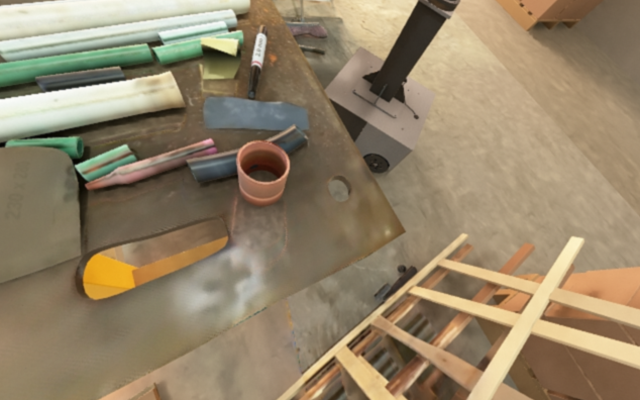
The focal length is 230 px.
Prompt: From this vantage point, how far off is the marker seen at (262, 33) (millimetres)? Digits only.
Response: 347

Prompt: Work out how far the orange-brown pipe seen at (249, 153) is from the camera's viewpoint. Report lengths in millimetres. Digits only.
Response: 230

Prompt: Say whether the wide white pipe seen at (16, 110) is located less than 500 mm from the camera that shot this.
Response: Yes.

Prompt: So how far away from us is the short green pipe seen at (180, 55) in this picture (millimetres)? Digits only.
Response: 294

Prompt: Tell me: point (443, 243) or point (72, 192), which is nearer the camera?
Response: point (72, 192)

Prompt: What's the distance from my viewpoint to point (237, 359) (millimetres)? Digits only.
Response: 825

Prompt: Point (371, 276) closer than point (62, 231)?
Response: No.

